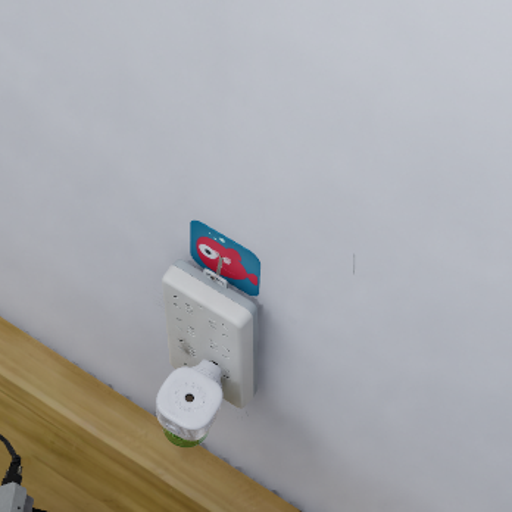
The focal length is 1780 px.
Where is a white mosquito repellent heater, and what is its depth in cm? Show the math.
Position in the image: (202, 378)
Edge pixels: (173, 433), (209, 360)
Apparent span = √((209 - 173)² + (433 - 360)²) = 81 px
Physical span ≈ 7.5 cm
Distance from the camera = focal length × physical span / apparent span = 1780 × 7.5 / 81 = 164.8 cm
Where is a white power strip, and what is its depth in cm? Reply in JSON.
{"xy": [196, 327], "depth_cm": 162.0}
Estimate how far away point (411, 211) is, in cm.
132.5
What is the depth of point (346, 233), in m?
1.405
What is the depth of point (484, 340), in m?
1.398
